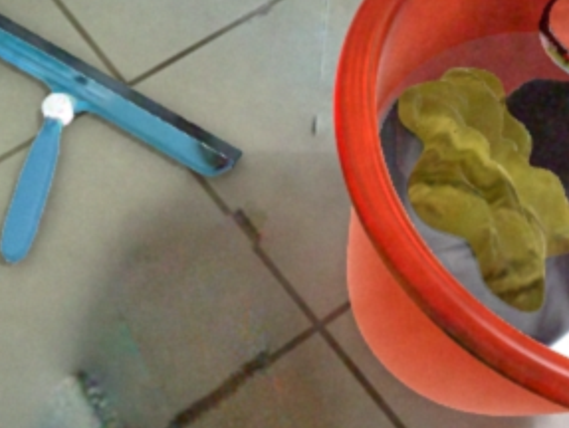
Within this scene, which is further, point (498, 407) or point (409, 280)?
point (498, 407)

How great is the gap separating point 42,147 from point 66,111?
4.3cm

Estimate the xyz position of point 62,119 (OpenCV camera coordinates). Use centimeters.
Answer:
(-21.1, -9.0, 73.0)

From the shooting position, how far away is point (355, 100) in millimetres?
448

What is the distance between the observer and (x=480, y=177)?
1.705ft

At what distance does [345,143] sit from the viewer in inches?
17.23

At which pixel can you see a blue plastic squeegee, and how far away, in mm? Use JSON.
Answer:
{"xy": [72, 86], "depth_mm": 743}

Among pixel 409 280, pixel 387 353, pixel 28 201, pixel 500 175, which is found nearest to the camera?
pixel 409 280

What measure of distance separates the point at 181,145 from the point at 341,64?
0.971ft

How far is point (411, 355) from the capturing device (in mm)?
553

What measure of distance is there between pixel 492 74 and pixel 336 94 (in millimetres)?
158

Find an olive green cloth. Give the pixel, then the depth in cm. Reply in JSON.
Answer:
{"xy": [516, 207], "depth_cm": 50.1}

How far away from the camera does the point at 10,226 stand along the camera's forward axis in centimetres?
67.2

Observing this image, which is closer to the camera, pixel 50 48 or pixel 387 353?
pixel 387 353

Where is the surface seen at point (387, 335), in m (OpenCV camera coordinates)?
(0.071, 0.087, 0.570)

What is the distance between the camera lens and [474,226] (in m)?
0.515

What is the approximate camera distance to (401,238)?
0.414 metres

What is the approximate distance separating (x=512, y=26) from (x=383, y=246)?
26.3 centimetres

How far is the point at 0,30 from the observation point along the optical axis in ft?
2.499
